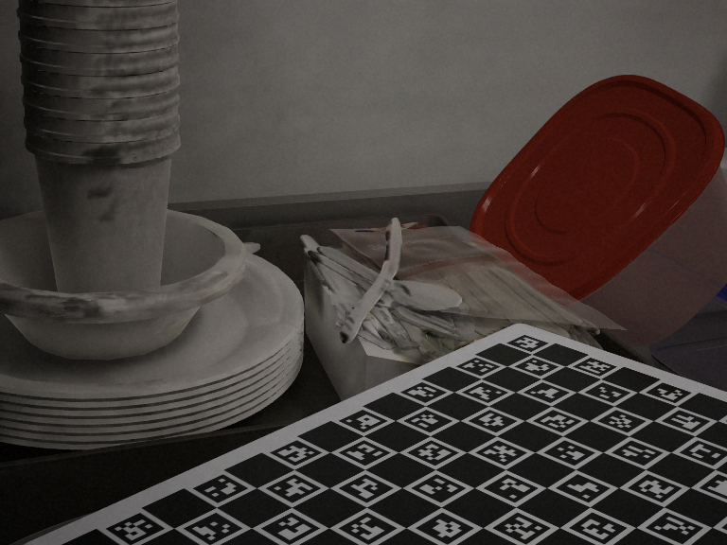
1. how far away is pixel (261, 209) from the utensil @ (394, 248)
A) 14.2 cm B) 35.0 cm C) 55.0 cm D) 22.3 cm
A
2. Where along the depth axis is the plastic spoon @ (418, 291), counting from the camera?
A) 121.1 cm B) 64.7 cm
B
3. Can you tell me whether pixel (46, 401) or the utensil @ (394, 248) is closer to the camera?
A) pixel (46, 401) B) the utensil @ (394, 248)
A
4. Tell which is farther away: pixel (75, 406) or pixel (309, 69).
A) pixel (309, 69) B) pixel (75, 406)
A
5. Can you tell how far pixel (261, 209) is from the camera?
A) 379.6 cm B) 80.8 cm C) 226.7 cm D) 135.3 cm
B
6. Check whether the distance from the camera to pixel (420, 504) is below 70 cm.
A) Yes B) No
A
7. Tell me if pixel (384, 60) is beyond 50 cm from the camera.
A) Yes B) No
A
